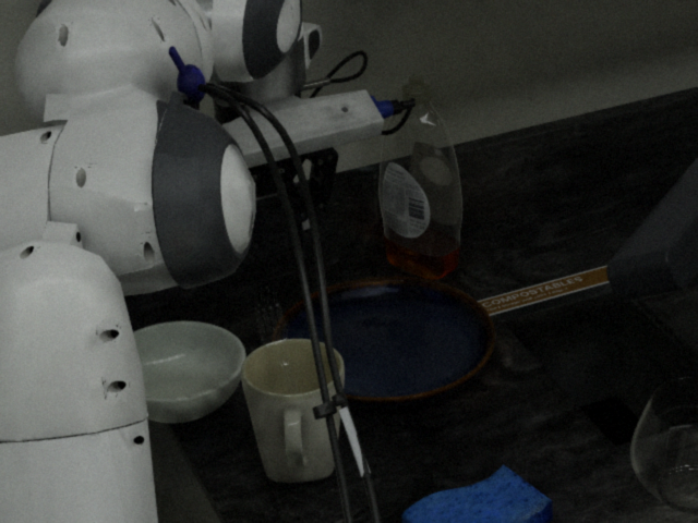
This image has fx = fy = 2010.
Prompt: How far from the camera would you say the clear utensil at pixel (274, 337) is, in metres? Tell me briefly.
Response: Maybe 1.85 meters.

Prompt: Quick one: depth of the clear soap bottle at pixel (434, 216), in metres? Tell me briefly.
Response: 2.09 meters.

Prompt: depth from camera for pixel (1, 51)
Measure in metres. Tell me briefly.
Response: It's about 1.94 meters away.

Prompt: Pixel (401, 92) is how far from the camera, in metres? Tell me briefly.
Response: That's 2.14 meters.

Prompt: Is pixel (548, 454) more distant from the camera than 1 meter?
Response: Yes

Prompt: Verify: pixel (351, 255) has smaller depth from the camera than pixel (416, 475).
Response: No

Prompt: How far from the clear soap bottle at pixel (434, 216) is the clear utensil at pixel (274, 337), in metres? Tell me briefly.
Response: Around 0.31 meters, point to point.

